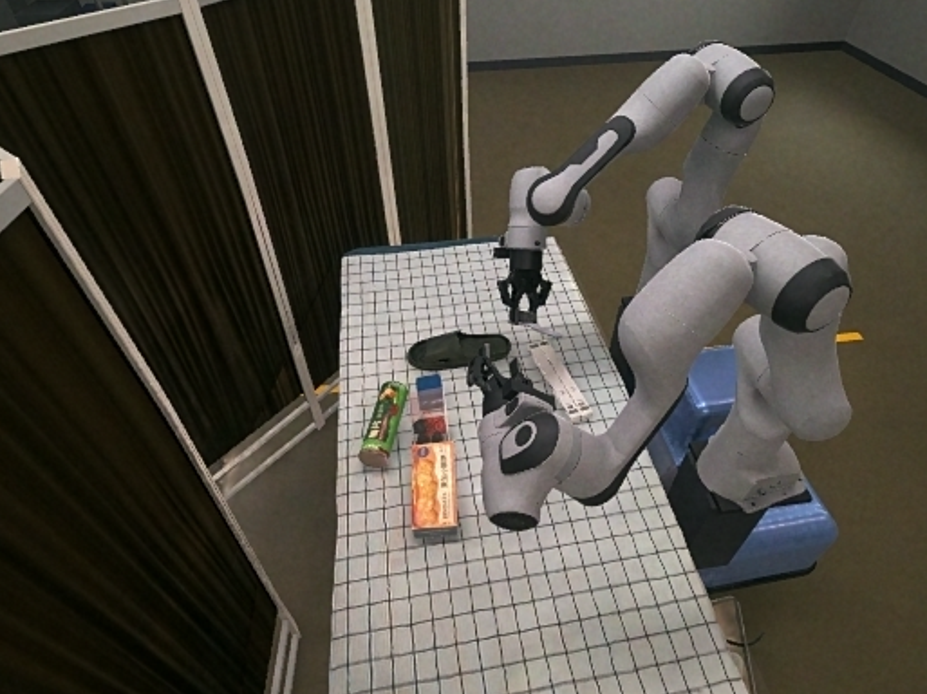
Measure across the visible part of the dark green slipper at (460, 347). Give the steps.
True size ≈ 27.2 cm
Endpoints: (406, 358), (507, 339)
Size in the image = sqrt((507 - 406)^2 + (358 - 339)^2) = 103 px
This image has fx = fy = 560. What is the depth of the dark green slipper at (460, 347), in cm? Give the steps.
Distance from the camera = focal length * true size / size in the image = 560 * 27.2 / 103 = 147.9 cm
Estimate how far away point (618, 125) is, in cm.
107.5
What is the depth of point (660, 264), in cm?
141.1
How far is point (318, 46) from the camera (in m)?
1.478
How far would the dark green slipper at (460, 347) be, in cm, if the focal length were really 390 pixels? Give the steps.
Distance from the camera = focal length * true size / size in the image = 390 * 27.2 / 103 = 103.0 cm
